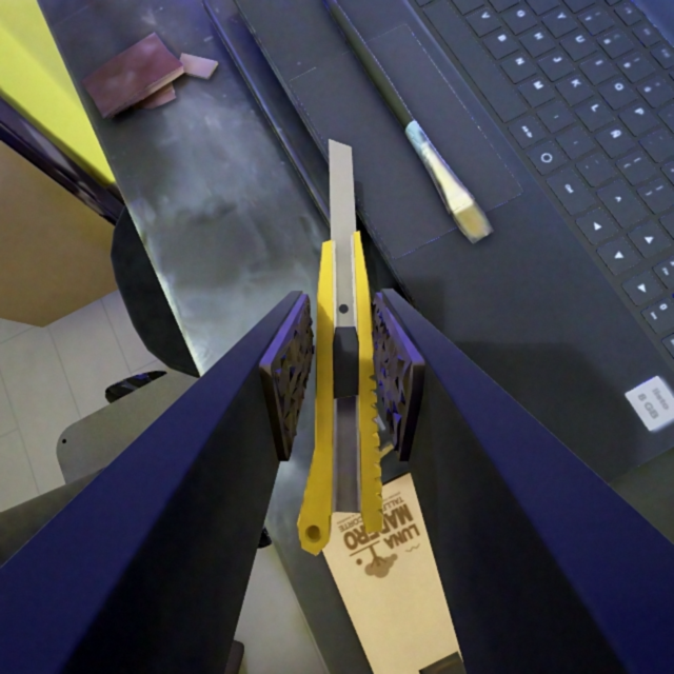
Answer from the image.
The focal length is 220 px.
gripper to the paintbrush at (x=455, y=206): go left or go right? right
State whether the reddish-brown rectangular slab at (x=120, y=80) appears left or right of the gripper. left
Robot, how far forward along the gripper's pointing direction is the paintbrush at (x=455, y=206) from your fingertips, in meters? ~0.057 m
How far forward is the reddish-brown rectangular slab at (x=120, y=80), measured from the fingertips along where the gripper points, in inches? ~6.2 in
